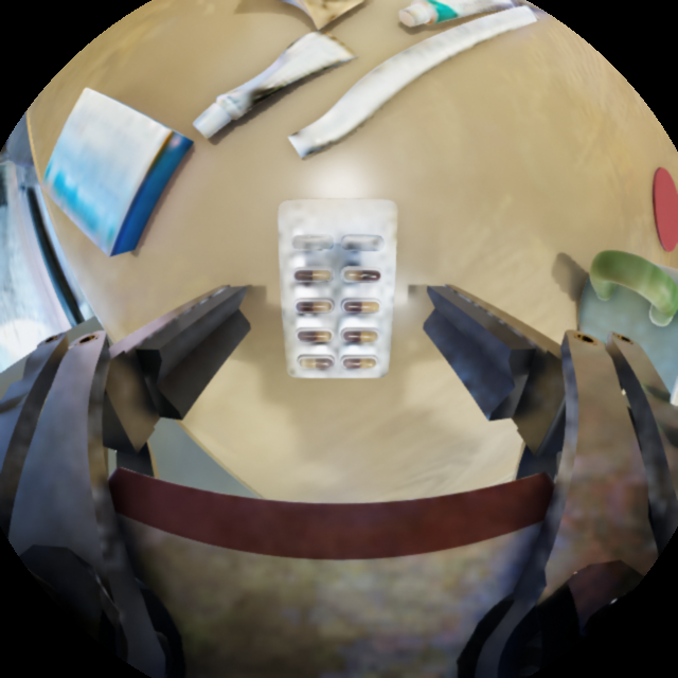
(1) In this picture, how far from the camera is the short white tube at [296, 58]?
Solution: Somewhere near 8.3 centimetres.
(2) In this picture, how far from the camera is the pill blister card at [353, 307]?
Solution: Somewhere near 13.5 centimetres.
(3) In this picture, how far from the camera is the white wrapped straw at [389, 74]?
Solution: Somewhere near 8.8 centimetres.
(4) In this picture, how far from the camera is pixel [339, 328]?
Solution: Somewhere near 14.5 centimetres.
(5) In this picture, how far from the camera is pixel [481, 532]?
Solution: Somewhere near 1.5 centimetres.
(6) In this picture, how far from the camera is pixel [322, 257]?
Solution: Somewhere near 13.1 centimetres.
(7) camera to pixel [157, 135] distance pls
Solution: Roughly 7.9 centimetres from the viewpoint.
